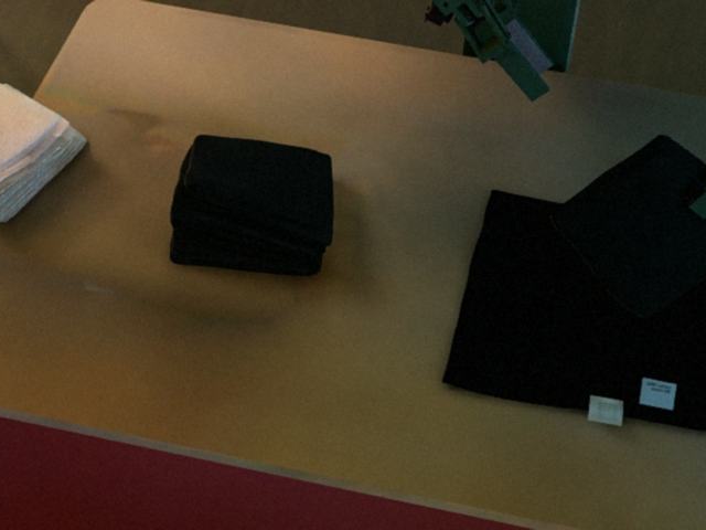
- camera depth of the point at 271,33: 6.9 feet
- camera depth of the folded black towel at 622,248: 5.4 feet
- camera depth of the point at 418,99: 6.7 feet
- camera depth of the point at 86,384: 5.6 feet
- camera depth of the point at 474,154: 6.4 feet
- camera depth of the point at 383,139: 6.5 feet
